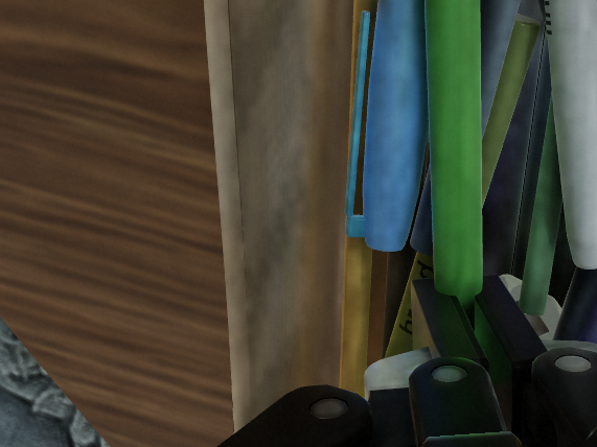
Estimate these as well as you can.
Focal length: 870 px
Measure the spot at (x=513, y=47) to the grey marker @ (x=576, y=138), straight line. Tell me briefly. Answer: It's about 2.0 cm.
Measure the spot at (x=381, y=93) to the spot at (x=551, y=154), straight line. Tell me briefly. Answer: It's about 3.7 cm.
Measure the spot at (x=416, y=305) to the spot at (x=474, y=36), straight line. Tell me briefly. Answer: It's about 5.0 cm.
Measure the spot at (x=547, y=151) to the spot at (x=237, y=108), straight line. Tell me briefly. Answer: It's about 7.3 cm.
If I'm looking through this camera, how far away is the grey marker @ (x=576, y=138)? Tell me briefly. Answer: 15.2 cm, roughly.
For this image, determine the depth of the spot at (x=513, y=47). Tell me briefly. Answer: Roughly 15.4 cm.
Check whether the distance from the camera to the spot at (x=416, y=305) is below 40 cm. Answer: Yes
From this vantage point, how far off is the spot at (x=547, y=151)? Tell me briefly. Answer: Maybe 16.5 cm.
